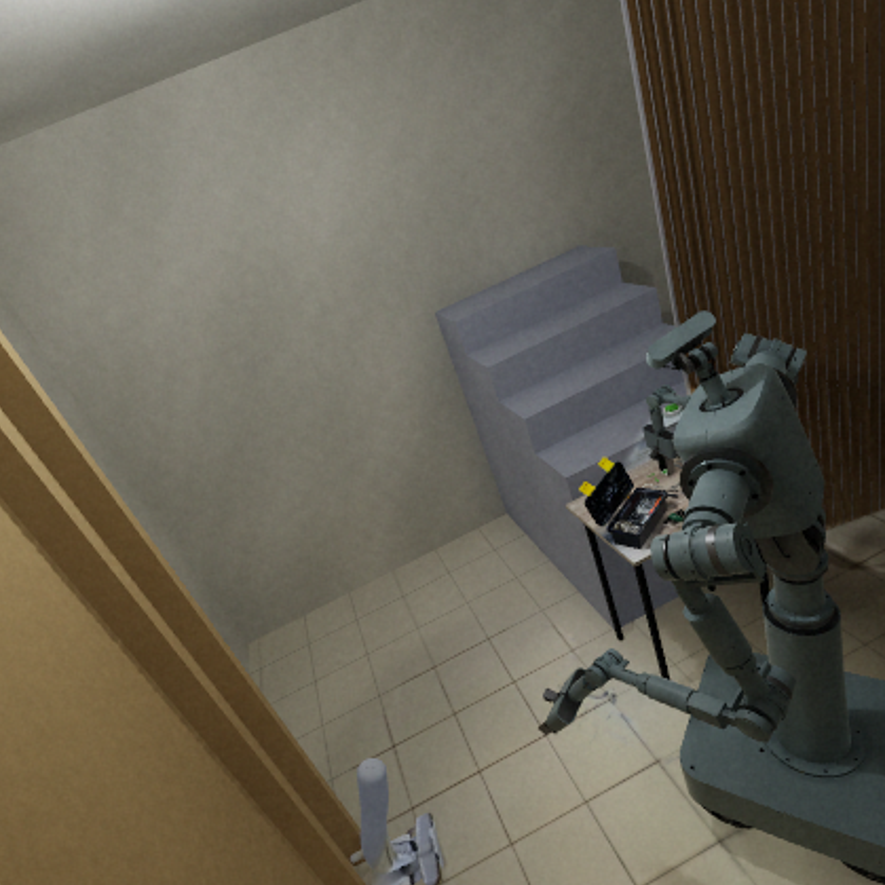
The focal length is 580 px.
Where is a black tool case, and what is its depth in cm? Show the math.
Pixel: (607, 503)
Edges: (586, 481), (654, 527)
Size in pixels = sqrt((654 - 586)^2 + (527 - 481)^2) = 82 px
True size ≈ 27.3 cm
Distance = focal length * true size / size in pixels = 580 * 27.3 / 82 = 193.1 cm
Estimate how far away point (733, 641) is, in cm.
107.9
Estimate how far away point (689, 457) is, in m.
1.181
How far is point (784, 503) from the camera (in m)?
1.170
